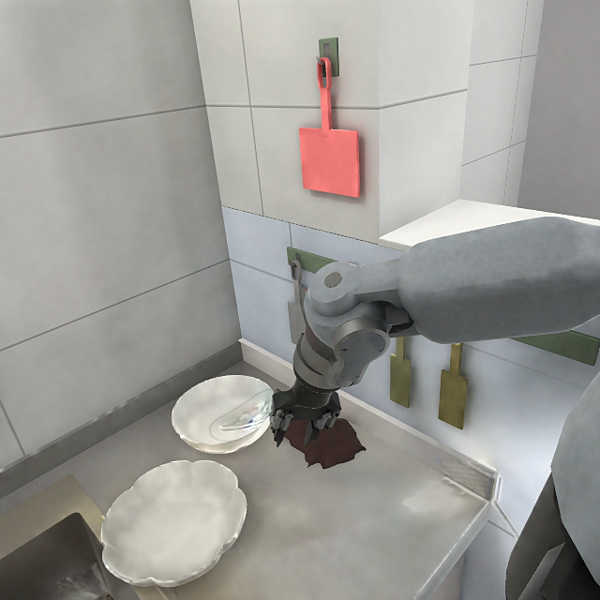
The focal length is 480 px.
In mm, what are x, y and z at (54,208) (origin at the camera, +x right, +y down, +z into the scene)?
(-377, -141, 736)

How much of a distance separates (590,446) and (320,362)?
406 millimetres

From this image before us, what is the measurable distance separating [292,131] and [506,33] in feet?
4.008

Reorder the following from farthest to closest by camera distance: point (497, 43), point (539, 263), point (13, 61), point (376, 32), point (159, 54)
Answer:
1. point (497, 43)
2. point (159, 54)
3. point (13, 61)
4. point (376, 32)
5. point (539, 263)

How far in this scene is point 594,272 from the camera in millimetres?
377

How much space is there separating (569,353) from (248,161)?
1.902 feet

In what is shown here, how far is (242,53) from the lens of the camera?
2.465 feet

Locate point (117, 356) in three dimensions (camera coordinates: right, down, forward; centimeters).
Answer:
(-33.7, 10.5, 88.3)

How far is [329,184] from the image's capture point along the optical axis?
702mm

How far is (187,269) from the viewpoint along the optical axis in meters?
0.937

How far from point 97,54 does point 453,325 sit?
0.654 meters

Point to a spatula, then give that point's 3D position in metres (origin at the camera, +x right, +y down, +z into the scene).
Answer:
[340, 163], at (0.057, -0.192, 0.672)

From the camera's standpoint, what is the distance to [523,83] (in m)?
1.735

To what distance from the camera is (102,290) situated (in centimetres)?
82.7

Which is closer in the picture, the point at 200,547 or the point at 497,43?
the point at 200,547

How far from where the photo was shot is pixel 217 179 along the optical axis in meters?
0.928

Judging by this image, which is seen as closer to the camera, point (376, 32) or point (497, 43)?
point (376, 32)

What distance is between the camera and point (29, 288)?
742 mm
